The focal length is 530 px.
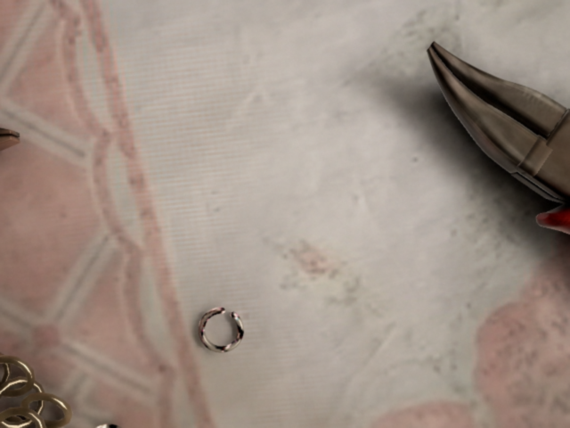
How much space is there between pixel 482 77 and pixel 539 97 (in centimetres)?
1.1

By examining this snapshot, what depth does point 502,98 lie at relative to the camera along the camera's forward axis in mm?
101

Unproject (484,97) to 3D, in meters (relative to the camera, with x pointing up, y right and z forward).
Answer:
(0.022, 0.038, 0.102)

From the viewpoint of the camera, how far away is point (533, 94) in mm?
100

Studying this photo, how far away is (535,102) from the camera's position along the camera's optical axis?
0.329ft

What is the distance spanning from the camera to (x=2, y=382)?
106 millimetres

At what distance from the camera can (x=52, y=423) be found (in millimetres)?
105

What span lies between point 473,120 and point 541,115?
0.01m

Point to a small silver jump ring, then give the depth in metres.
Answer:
[240, 329], 0.106 metres

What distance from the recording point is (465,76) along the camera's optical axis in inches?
3.95

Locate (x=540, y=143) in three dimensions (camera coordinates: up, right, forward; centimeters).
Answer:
(1.3, 4.8, 10.0)

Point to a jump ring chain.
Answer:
(7, 416)

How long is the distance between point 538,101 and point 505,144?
0.034 feet

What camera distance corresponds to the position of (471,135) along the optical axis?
0.345ft

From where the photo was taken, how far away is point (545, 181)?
0.10m
